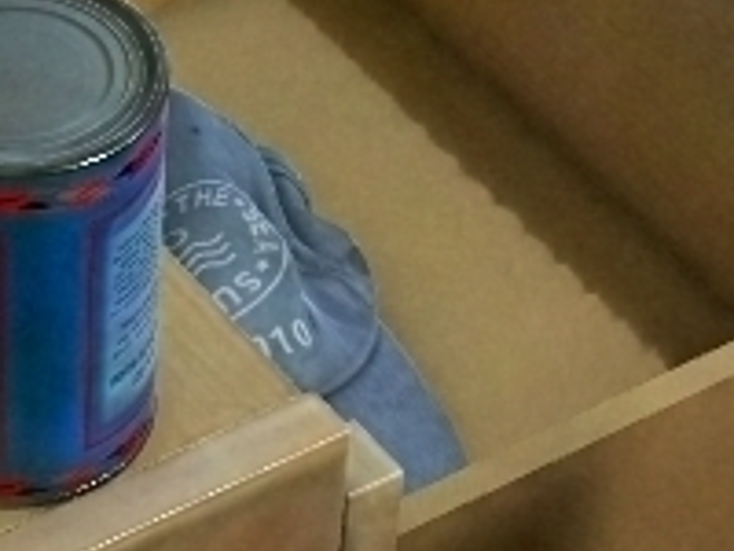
What depth would a depth sensor at the camera report for the point at <563, 189>? Tell me briefly.
4.3 feet or so.
Work out whether the point at <500, 314> or the blue can at <64, 86> is the more distant one. Answer in a sentence.
The farther one is the point at <500, 314>.
Find the depth of the open wooden drawer at <361, 512>. Tell me briefly.
Depth: 3.2 feet.
In this picture, how far from the camera is the point at <614, 358>? Tell me briefly.
Close to 4.1 feet.
Tell me if the point at <456, 20> is beyond 2 feet from the camera. Return a boolean.
True
